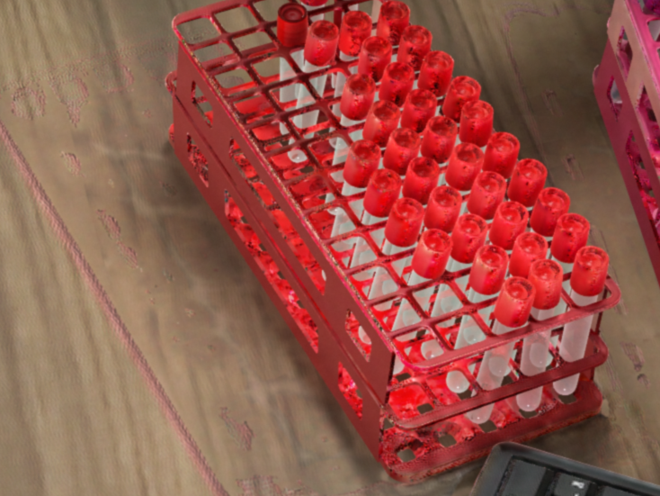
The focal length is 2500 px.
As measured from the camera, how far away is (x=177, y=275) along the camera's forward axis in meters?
1.141

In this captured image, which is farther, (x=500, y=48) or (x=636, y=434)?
(x=500, y=48)

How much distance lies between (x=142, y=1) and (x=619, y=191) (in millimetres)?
269

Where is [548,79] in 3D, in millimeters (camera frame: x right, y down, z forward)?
(109, -84, 1248)

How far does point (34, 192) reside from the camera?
1.176 m

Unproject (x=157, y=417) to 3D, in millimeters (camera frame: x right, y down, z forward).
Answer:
(-74, 73, 1079)

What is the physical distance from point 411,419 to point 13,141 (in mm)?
278

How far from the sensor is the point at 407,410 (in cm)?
108.0

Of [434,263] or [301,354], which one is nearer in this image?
[434,263]

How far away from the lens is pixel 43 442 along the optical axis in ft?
3.498

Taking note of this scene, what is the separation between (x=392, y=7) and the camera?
1.148 metres

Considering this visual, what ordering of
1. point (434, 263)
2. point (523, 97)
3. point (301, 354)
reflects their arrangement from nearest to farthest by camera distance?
point (434, 263) → point (301, 354) → point (523, 97)

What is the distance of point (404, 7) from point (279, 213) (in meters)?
0.112

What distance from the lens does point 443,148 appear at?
1.087 meters

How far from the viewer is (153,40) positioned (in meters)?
1.258

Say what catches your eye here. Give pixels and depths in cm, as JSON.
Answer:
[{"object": "red tube rack", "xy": [369, 366], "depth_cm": 104.4}]

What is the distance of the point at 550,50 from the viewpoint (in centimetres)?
126.4
